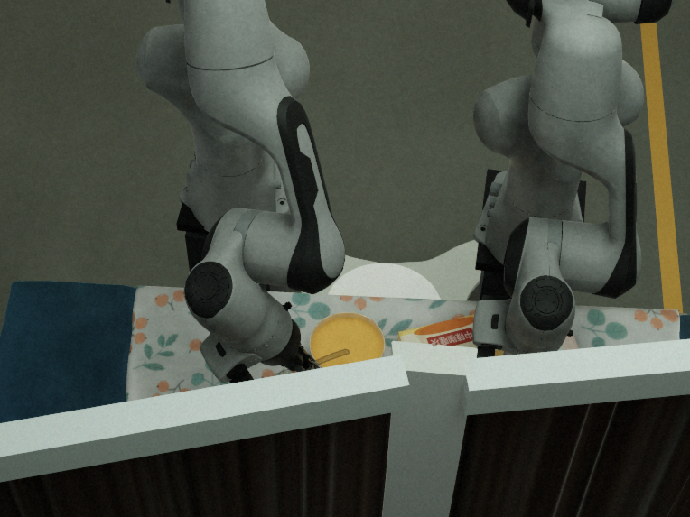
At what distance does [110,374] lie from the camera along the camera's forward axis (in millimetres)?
2119

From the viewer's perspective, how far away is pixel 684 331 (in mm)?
2182

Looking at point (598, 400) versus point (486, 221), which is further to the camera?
point (486, 221)

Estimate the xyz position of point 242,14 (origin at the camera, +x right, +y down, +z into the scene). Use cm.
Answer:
(-12.3, -29.3, 164.2)

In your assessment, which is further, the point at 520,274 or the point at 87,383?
the point at 87,383

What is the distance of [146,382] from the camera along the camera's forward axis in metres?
2.109

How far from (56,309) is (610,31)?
3.341 ft

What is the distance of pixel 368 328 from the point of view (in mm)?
2117

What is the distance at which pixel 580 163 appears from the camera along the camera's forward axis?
5.661ft

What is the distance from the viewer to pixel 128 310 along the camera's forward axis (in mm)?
2190

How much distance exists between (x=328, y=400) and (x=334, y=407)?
11 mm

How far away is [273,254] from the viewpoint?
5.741ft

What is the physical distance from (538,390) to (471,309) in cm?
130.9

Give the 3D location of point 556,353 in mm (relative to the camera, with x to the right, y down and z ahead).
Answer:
(139, 62, 899)

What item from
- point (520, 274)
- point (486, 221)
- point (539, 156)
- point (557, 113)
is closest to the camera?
point (557, 113)

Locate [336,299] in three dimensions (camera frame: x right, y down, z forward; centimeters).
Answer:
(-1.4, 6.6, 220.5)

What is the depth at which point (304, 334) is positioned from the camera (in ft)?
7.107

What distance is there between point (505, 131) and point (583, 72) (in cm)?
30.9

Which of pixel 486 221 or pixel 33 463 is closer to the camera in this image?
pixel 33 463

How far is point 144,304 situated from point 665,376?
1.403 meters

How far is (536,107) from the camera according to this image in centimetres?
170.0

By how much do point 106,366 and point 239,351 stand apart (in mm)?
378

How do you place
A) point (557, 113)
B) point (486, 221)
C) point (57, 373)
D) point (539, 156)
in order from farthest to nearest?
point (486, 221) > point (57, 373) > point (539, 156) > point (557, 113)
